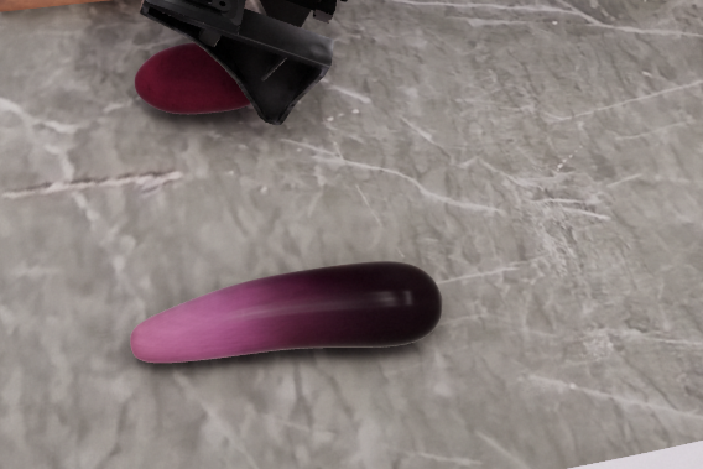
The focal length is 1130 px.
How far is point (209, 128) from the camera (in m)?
0.672
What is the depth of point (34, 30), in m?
0.729
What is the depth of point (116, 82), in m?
0.698
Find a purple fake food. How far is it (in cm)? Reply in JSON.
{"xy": [329, 303], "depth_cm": 55.8}
